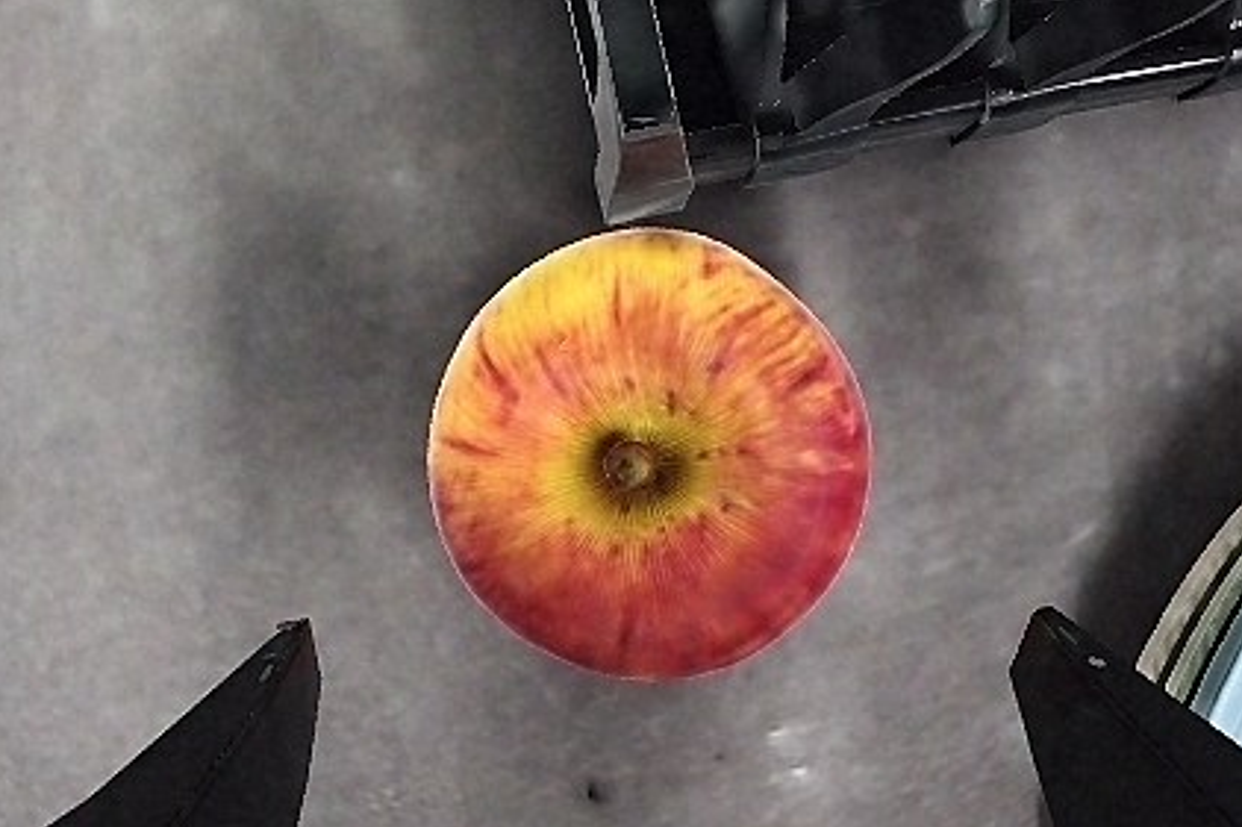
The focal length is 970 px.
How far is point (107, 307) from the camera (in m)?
0.194
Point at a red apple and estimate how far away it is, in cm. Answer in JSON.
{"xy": [616, 463], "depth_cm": 12.9}
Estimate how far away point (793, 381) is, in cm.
12.8
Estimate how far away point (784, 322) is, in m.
0.130
